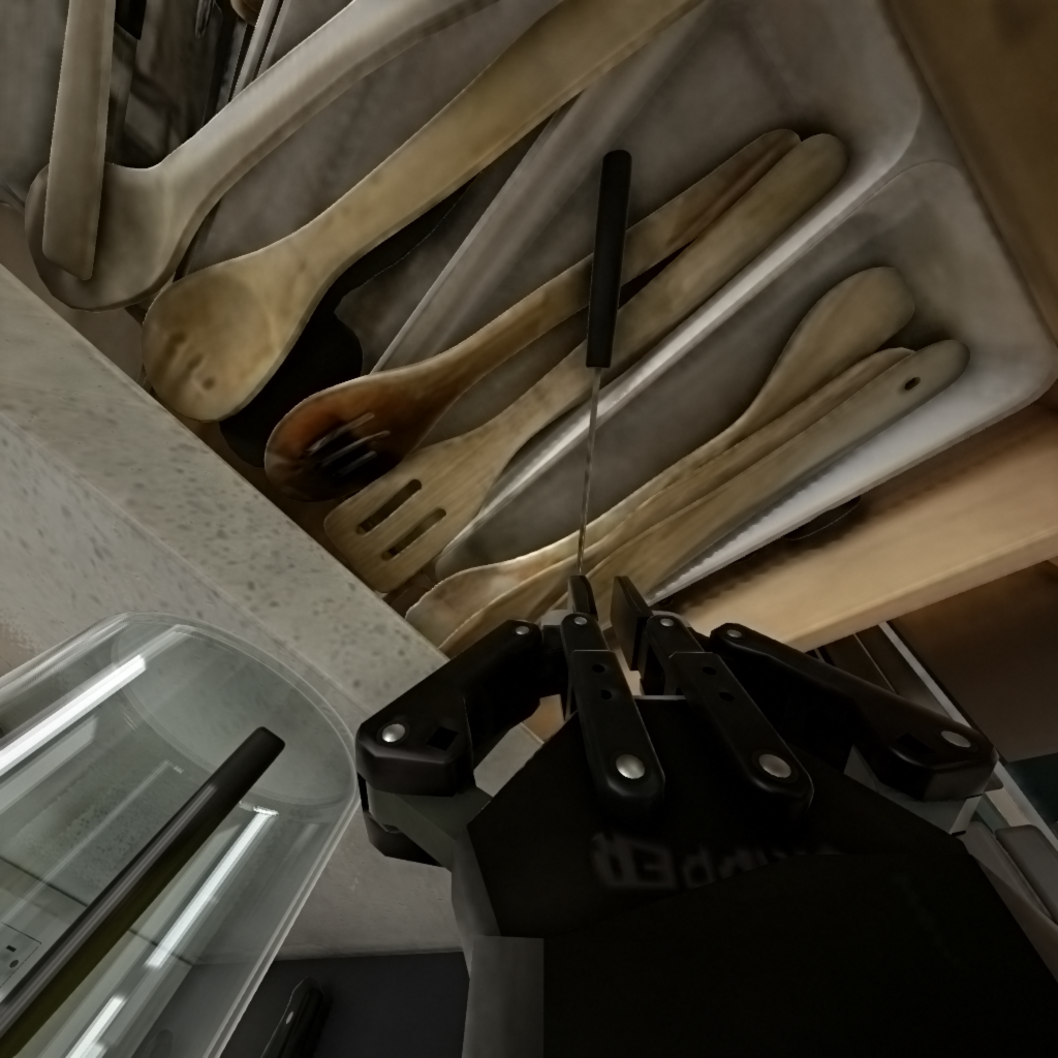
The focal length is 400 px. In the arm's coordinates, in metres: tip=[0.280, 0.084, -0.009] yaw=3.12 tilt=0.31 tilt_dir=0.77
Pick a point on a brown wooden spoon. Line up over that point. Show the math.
Brown wooden spoon: pixel (408, 419)
Spot straight below the gripper: (604, 538)
Error right in the image ≈ -0.106 m
Error up in the image ≈ 0.057 m
Image right, in the arm's axes = (cos(yaw), sin(yaw)) = (cos(3.12), sin(3.12)) = (-1.000, 0.022)
Image up, in the arm's axes = (-sin(yaw), cos(yaw)) = (-0.022, -1.000)
Move = error right × image right + error up × image up = -0.106 × (-1.000, 0.022) + 0.057 × (-0.022, -1.000) = (0.105, -0.059) m
Target = tip + move = (0.280, 0.084) + (0.105, -0.059) = (0.385, 0.025) m
Distance to move = √(0.105² + (-0.059)²) = 0.120 m
Already lined up (within 0.02 m)? 0.120 ≥ 0.02, so no
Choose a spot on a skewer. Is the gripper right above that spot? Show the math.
Skewer: pixel (610, 222)
Spot straight below the gripper: (604, 538)
Error right in the image ≈ -0.013 m
Error up in the image ≈ 0.139 m
Image right, in the arm's axes = (cos(yaw), sin(yaw)) = (cos(3.12), sin(3.12)) = (-1.000, 0.022)
Image up, in the arm's axes = (-sin(yaw), cos(yaw)) = (-0.022, -1.000)
Move = error right × image right + error up × image up = -0.013 × (-1.000, 0.022) + 0.139 × (-0.022, -1.000) = (0.010, -0.139) m
Target = tip + move = (0.280, 0.084) + (0.010, -0.139) = (0.290, -0.055) m
Distance to move = √(0.010² + (-0.139)²) = 0.139 m
Lined up (within 0.02 m)? 0.139 ≥ 0.02, so no
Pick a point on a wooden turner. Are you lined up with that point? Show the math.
Wooden turner: pixel (857, 414)
Spot straight below the gripper: (604, 538)
Error right in the image ≈ 0.105 m
Error up in the image ≈ 0.069 m
Image right, in the arm's axes = (cos(yaw), sin(yaw)) = (cos(3.12), sin(3.12)) = (-1.000, 0.022)
Image up, in the arm's axes = (-sin(yaw), cos(yaw)) = (-0.022, -1.000)
Move = error right × image right + error up × image up = 0.105 × (-1.000, 0.022) + 0.069 × (-0.022, -1.000) = (-0.107, -0.067) m
Target = tip + move = (0.280, 0.084) + (-0.107, -0.067) = (0.173, 0.017) m
Distance to move = √((-0.107)² + (-0.067)²) = 0.126 m
Lined up (within 0.02 m)? 0.126 ≥ 0.02, so no
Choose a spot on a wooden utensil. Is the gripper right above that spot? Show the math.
Wooden utensil: pixel (439, 470)
Spot straight below the gripper: (604, 538)
Error right in the image ≈ -0.096 m
Error up in the image ≈ 0.028 m
Image right, in the arm's axes = (cos(yaw), sin(yaw)) = (cos(3.12), sin(3.12)) = (-1.000, 0.022)
Image up, in the arm's axes = (-sin(yaw), cos(yaw)) = (-0.022, -1.000)
Move = error right × image right + error up × image up = -0.096 × (-1.000, 0.022) + 0.028 × (-0.022, -1.000) = (0.095, -0.030) m
Target = tip + move = (0.280, 0.084) + (0.095, -0.030) = (0.375, 0.054) m
Distance to move = √(0.095² + (-0.030)²) = 0.100 m
Lined up (within 0.02 m)? 0.100 ≥ 0.02, so no
